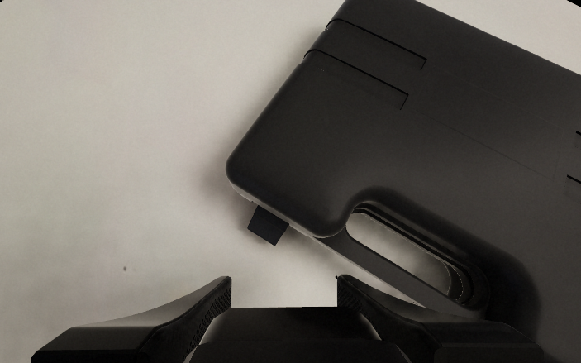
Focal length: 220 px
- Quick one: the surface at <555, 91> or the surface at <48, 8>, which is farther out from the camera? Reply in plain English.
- the surface at <48, 8>
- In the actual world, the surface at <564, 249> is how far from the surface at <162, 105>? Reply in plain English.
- Just about 30.5 cm.
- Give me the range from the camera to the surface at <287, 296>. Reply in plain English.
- The depth is 16.6 cm.
